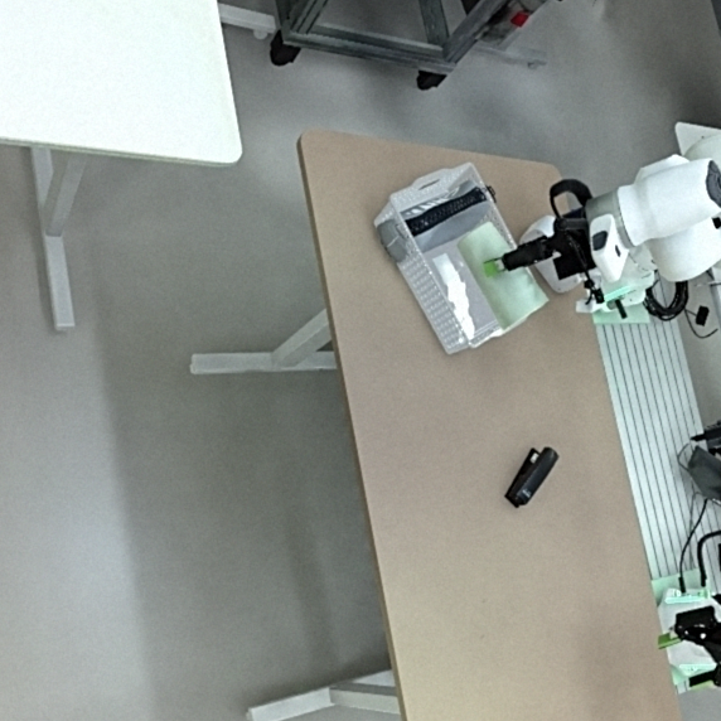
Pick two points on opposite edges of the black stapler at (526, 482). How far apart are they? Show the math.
Physical size ≈ 12.2 cm
Endpoints: (513, 505), (549, 446)
Size in the image = √((549 − 513)² + (505 − 446)²) = 69 px
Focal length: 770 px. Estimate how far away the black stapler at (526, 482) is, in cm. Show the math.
Distance from the camera = focal length × physical size / size in the image = 770 × 12.2 / 69 = 136.1 cm
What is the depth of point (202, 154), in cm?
116.8
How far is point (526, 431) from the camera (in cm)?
140.4
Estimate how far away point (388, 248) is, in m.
1.310
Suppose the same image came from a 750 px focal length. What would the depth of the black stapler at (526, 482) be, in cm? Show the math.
Distance from the camera = focal length × physical size / size in the image = 750 × 12.2 / 69 = 132.6 cm
